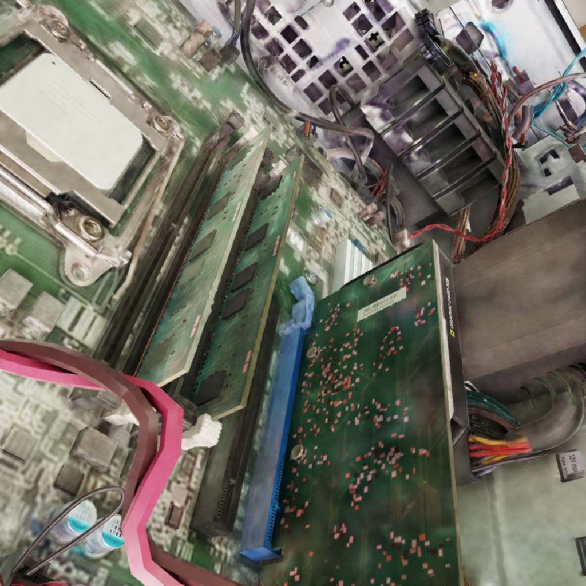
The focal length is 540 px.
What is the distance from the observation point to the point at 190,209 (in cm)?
21.7

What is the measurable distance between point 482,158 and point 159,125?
223 millimetres

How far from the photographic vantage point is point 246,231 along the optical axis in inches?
8.95

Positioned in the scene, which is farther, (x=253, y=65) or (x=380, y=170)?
(x=380, y=170)

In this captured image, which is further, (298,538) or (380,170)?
(380,170)

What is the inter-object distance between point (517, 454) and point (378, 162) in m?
0.211

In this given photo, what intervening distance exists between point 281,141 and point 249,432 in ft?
0.603

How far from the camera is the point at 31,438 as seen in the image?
13.3 cm

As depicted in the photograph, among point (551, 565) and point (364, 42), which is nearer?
point (551, 565)

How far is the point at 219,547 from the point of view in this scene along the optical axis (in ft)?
0.523

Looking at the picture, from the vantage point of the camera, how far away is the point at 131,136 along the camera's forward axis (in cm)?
19.8

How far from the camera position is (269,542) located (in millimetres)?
161

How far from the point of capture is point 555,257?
28.5 centimetres

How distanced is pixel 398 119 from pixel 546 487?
0.220 m

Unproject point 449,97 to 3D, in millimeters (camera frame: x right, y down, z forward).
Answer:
(94, -118, 327)

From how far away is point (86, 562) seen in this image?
0.427 ft

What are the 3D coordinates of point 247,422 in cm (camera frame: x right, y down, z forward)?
(-1.5, 4.2, 17.6)
